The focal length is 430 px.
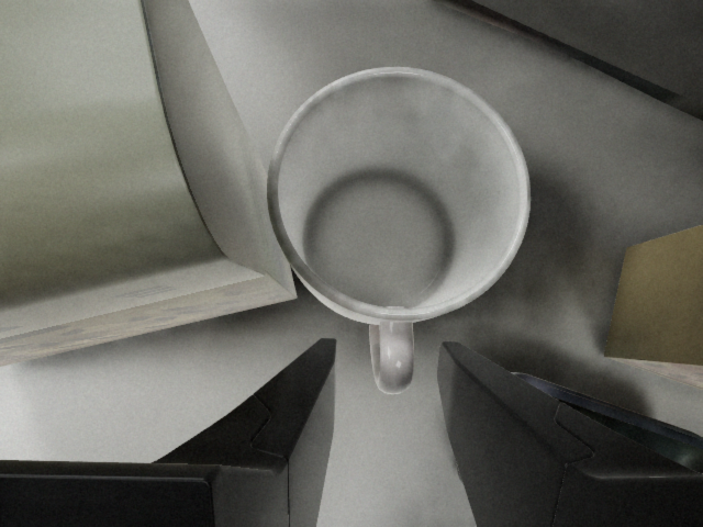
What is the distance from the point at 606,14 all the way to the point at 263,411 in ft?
0.468

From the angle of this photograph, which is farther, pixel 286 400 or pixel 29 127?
pixel 286 400

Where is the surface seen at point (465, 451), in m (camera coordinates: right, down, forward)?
(0.022, 0.037, 0.085)

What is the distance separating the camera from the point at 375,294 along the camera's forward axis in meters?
0.147

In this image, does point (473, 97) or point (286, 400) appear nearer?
point (286, 400)

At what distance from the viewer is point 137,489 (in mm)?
30

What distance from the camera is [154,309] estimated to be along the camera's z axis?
9.4cm

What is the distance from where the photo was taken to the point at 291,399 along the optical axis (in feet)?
0.227

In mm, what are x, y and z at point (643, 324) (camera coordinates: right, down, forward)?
(90, 19, 133)

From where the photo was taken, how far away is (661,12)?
0.373ft

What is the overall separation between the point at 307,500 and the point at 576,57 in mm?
179

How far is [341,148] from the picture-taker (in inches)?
5.16

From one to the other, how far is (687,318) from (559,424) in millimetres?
81

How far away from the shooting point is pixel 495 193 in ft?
0.365

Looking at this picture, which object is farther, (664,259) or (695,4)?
(664,259)

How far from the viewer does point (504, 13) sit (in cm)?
15.5

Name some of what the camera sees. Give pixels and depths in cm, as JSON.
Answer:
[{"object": "white small cup", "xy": [357, 183], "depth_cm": 15.3}]

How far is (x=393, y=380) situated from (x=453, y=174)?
0.068 meters
